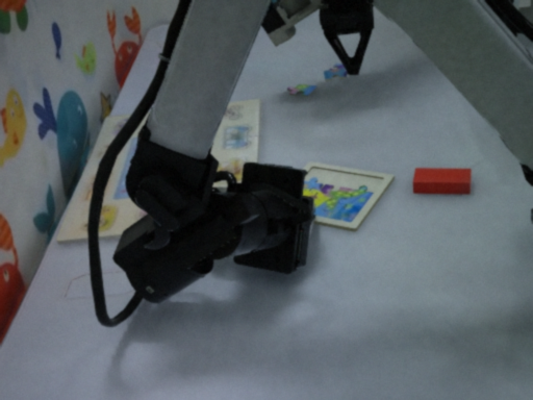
The real-world distance between the red block at (x=433, y=184) and the wooden puzzle tray at (x=323, y=173) is approximately 13 centimeters.
The length of the red block is about 6 centimeters.
Seen from the camera, the red block lies at a depth of 89 centimeters.
